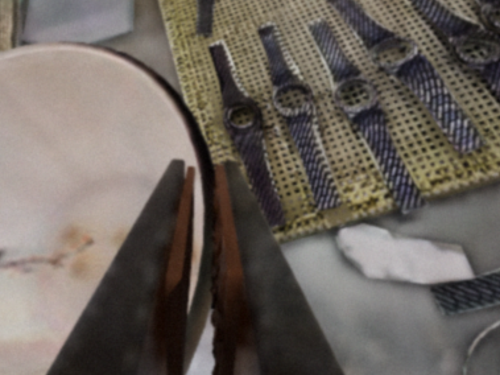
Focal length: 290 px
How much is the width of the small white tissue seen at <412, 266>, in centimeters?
About 3.4 centimeters across.
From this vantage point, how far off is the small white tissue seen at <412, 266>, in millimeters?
Roughly 214 millimeters from the viewpoint.
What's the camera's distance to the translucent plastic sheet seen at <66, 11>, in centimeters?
About 41.7 centimeters from the camera.
